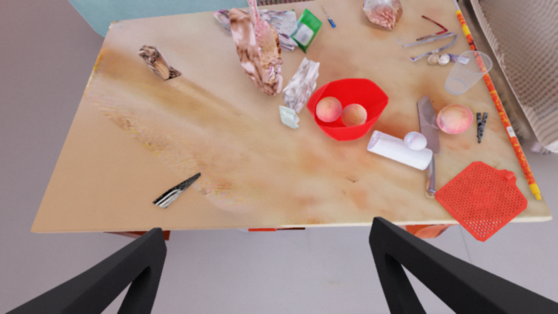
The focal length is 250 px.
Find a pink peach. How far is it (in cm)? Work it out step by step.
Position in the image: (446, 122)
Edges: (454, 104), (454, 133)
Apparent span = 133 - 104 = 29 px
Physical span ≈ 7.1 cm
Depth = focal length * physical span / apparent span = 250 * 7.1 / 29 = 61.2 cm
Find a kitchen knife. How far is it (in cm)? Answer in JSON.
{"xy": [429, 111], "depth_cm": 68.4}
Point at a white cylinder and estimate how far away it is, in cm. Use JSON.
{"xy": [418, 153], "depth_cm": 59.3}
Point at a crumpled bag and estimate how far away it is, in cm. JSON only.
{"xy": [307, 75], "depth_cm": 67.8}
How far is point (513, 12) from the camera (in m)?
1.06
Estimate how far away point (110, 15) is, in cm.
135.2
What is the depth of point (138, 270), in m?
0.09
